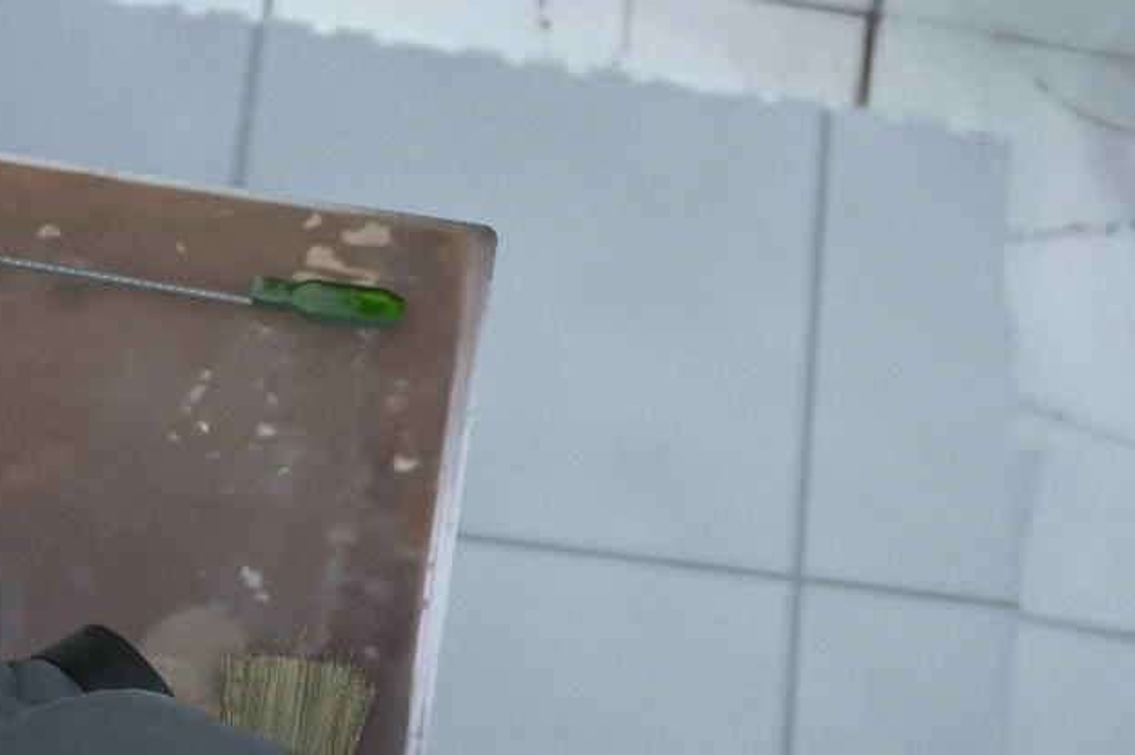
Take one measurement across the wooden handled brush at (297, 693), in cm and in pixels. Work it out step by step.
Physical size ≈ 5.2 cm
Edge pixels: (223, 661), (363, 722)
Apparent size = √((363 − 223)² + (722 − 661)²) = 153 px
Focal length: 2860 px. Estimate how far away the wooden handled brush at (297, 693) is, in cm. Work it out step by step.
Depth = focal length × physical size ÷ apparent size = 2860 × 5.2 ÷ 153 = 97.2 cm
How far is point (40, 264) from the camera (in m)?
1.03
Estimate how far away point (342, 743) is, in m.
0.98
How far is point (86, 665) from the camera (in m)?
0.61
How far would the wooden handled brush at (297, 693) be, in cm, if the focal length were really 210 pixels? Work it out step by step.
Depth = focal length × physical size ÷ apparent size = 210 × 5.2 ÷ 153 = 7.1 cm
